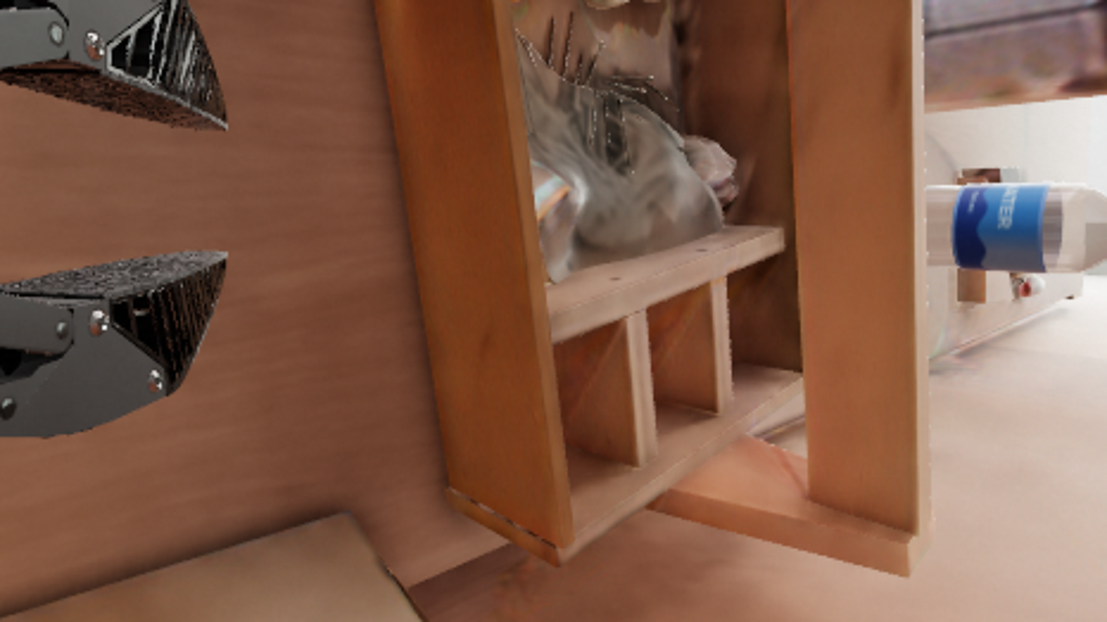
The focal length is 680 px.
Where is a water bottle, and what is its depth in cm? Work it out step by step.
Pixel: (965, 217)
Edges: (1052, 182), (1052, 272)
Size in the image = 272 − 182 = 90 px
Actual size ≈ 7.5 cm
Distance = focal length × actual size ÷ size in the image = 680 × 7.5 ÷ 90 = 56.7 cm
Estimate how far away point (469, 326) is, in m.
0.346
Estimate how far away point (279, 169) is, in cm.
32.3
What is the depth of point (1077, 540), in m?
0.485
